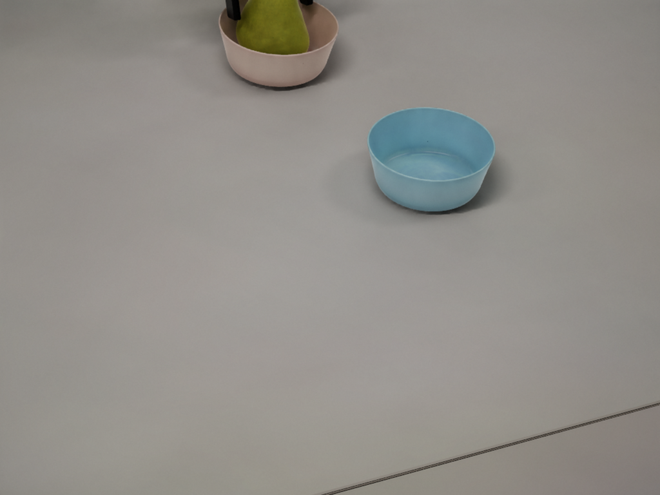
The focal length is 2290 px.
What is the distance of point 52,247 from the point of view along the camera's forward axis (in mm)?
2034

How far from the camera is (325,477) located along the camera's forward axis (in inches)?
71.52

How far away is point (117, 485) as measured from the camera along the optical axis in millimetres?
1797

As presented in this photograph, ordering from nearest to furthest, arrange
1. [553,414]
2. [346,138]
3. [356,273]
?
[553,414], [356,273], [346,138]

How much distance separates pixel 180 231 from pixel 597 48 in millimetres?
534

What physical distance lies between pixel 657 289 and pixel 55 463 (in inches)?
22.43

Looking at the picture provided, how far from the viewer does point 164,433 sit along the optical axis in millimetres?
1848

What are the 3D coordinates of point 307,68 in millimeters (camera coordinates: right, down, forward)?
(-22, -175, 2241)

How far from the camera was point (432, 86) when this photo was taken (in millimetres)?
2275

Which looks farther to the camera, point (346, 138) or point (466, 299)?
point (346, 138)

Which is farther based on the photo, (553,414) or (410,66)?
(410,66)

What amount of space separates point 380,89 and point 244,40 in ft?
0.469

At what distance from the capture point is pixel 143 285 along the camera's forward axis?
78.69 inches

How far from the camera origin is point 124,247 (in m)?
2.040

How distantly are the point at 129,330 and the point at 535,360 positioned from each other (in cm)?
34.6

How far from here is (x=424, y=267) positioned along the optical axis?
2041mm

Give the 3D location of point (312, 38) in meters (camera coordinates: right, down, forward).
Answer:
(-0.018, -0.211, 2.310)
